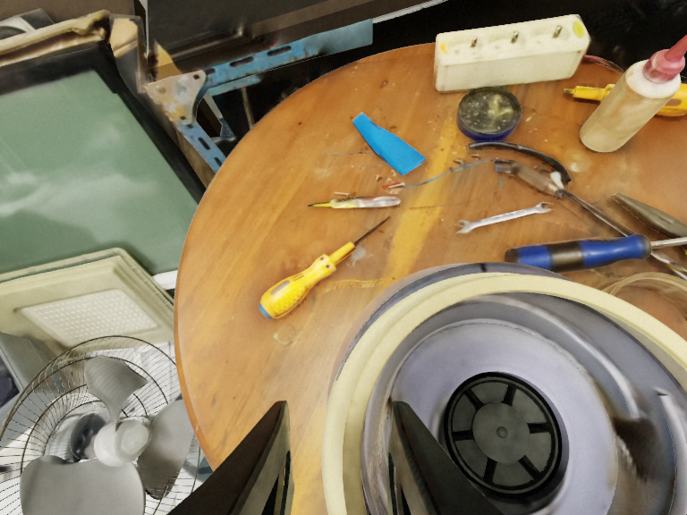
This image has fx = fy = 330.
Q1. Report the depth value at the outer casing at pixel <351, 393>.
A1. Roughly 127 millimeters.

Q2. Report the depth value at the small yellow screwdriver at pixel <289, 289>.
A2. Roughly 312 millimeters.

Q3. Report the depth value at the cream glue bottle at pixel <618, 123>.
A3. Roughly 302 millimeters.

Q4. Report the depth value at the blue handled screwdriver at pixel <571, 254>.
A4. Roughly 280 millimeters.

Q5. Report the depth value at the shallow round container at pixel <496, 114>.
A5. Roughly 366 millimeters.

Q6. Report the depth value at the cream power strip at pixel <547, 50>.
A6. Roughly 352 millimeters.

